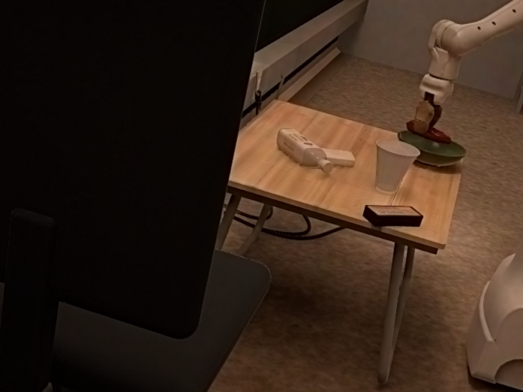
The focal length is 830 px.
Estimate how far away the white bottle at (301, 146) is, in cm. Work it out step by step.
Physical span ≈ 6.6 cm
Opposite edges: (293, 158), (307, 138)
Apparent span = √((307 − 293)² + (158 − 138)²) = 24 px
Distance = focal length × physical span ÷ apparent span = 830 × 6.6 ÷ 24 = 228.2 cm
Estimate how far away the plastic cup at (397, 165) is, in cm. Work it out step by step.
Physical span ≈ 12.5 cm
Opposite edges: (397, 188), (398, 140)
Apparent span = √((398 − 397)² + (188 − 140)²) = 48 px
Distance = focal length × physical span ÷ apparent span = 830 × 12.5 ÷ 48 = 216.1 cm
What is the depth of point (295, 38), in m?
3.87
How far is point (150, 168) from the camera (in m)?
0.95
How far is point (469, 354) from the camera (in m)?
2.26
